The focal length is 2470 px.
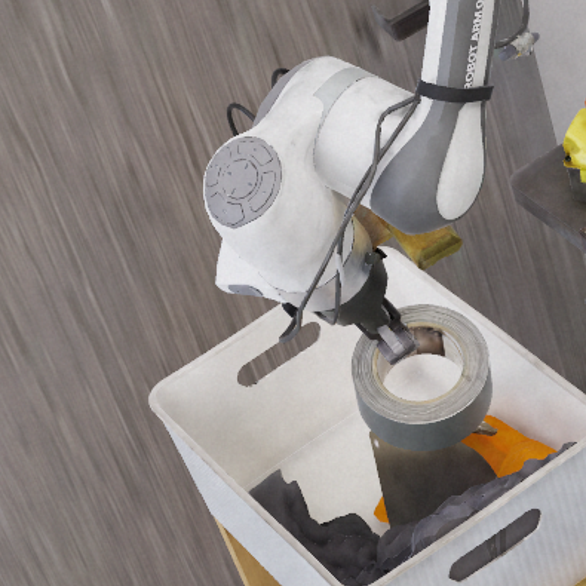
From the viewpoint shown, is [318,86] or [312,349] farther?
[312,349]

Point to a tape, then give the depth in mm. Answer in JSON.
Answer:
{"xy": [463, 414], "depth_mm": 2126}

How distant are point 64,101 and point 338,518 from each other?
0.495 meters

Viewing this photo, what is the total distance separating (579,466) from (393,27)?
0.548 metres

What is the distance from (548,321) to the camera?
2.909 metres

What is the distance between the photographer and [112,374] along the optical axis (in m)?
2.664

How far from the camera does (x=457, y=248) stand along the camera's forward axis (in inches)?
79.52

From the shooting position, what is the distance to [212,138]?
8.384 feet

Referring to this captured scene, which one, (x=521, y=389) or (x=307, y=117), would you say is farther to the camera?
(x=521, y=389)

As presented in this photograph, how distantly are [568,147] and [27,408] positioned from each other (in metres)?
0.658

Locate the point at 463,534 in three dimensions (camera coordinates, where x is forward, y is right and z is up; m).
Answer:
(2.139, 0.148, -0.210)

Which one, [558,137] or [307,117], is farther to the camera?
[558,137]

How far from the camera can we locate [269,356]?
2.748 m

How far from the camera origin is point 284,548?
7.312 feet

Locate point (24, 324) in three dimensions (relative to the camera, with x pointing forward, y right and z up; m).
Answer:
(2.577, -0.279, -0.032)

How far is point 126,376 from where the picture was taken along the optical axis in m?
2.674

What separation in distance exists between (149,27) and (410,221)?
2.083ft

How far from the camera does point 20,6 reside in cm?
237.3
